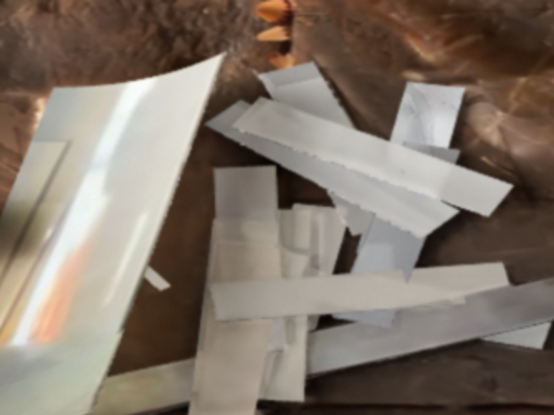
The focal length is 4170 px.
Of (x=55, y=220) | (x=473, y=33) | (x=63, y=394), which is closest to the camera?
(x=63, y=394)

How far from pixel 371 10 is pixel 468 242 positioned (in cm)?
16.3

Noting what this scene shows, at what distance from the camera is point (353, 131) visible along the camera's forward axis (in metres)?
1.69

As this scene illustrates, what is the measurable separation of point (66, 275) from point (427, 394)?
0.496 ft

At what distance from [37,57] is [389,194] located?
177mm

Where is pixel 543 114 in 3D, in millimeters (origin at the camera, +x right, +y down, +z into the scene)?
(109, -38, 1703)

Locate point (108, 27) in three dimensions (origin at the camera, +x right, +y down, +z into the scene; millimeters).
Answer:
(-71, -76, 1755)

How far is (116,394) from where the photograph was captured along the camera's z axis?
1.56m

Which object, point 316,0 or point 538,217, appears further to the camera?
point 316,0

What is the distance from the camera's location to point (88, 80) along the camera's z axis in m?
1.73

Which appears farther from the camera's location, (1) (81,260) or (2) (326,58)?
(2) (326,58)

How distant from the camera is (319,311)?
5.234 ft

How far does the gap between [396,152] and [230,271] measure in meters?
0.10

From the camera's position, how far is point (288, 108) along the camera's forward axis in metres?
1.70

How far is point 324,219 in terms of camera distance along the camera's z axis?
1646 millimetres

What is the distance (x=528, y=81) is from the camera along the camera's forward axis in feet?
5.65

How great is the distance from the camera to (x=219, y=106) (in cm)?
171.0
